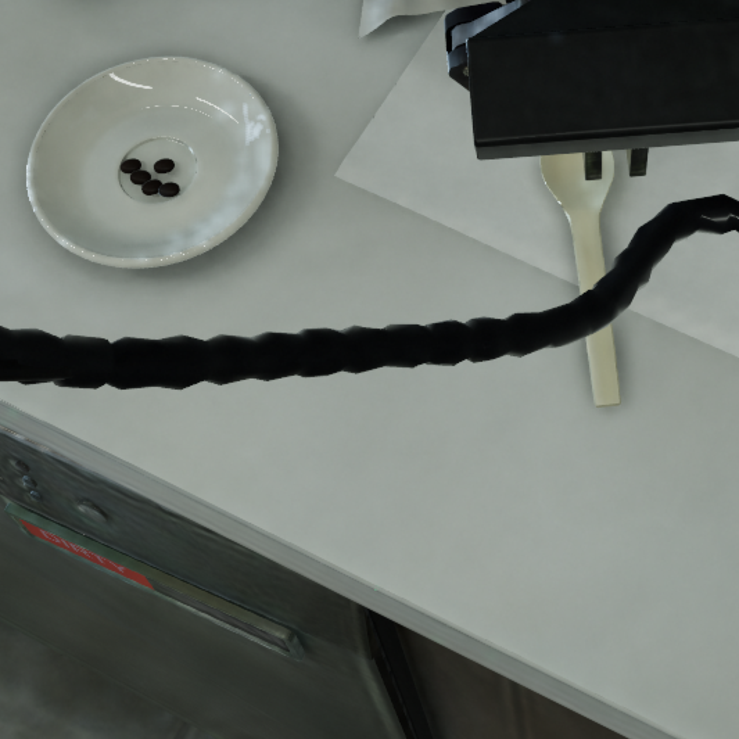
Operator: Measured side to side, is the white plate located at (115, 125) larger than 9 cm? Reply YES or NO.
Robot: YES
